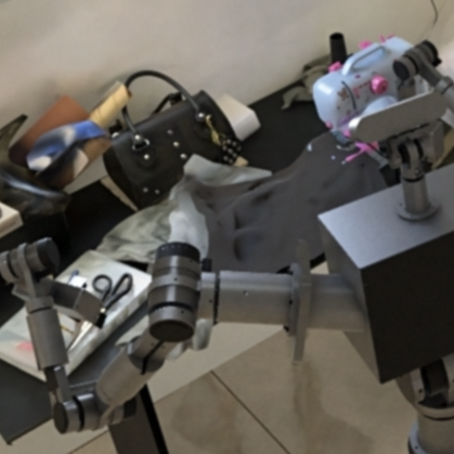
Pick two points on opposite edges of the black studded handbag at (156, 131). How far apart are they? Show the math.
Real size ≈ 28.5 cm
Endpoints: (103, 158), (216, 103)
Size in pixels = √((216 - 103)² + (158 - 103)²) = 126 px
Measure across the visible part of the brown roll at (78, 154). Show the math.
Real size ≈ 15.0 cm
Endpoints: (46, 185), (100, 135)
Size in pixels = √((100 - 46)² + (185 - 135)²) = 74 px
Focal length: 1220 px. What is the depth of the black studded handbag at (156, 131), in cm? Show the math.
Depth = focal length · real size / size in pixels = 1220 · 28.5 / 126 = 276.0 cm
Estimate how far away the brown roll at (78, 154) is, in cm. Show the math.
Depth = focal length · real size / size in pixels = 1220 · 15.0 / 74 = 247.3 cm
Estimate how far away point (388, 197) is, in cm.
201.3
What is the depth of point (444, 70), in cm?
313.4
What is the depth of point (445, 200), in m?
1.986
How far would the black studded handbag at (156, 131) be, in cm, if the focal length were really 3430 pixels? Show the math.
Depth = focal length · real size / size in pixels = 3430 · 28.5 / 126 = 775.8 cm
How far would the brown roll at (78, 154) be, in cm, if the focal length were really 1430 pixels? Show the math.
Depth = focal length · real size / size in pixels = 1430 · 15.0 / 74 = 289.9 cm
